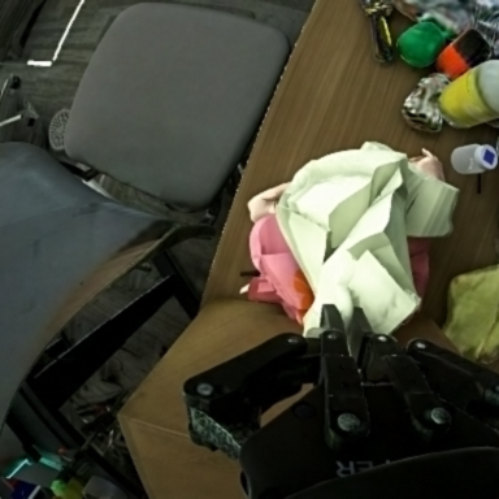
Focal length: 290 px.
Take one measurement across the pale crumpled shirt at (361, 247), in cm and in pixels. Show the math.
Actual span ≈ 9.7 cm
Edges: (276, 210), (411, 270)
Span in the image = √((411 - 276)² + (270 - 210)²) = 148 px
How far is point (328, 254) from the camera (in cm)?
17.4
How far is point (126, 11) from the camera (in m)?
0.457
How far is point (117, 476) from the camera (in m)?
0.374
